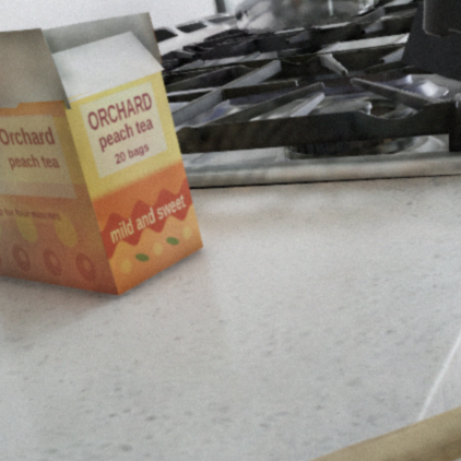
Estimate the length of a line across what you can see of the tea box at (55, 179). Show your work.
Real size ≈ 14.0 cm
Edges: (22, 29), (79, 288)
Size in pixels = √((79 - 22)² + (288 - 29)²) = 265 px
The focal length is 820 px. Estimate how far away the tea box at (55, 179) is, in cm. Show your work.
Distance from the camera = focal length · real size / size in pixels = 820 · 14.0 / 265 = 43.3 cm
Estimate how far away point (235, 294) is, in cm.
41.4
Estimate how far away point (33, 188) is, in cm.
44.6
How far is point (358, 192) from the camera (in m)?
0.531
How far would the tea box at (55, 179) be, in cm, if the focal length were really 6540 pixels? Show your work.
Distance from the camera = focal length · real size / size in pixels = 6540 · 14.0 / 265 = 345.5 cm
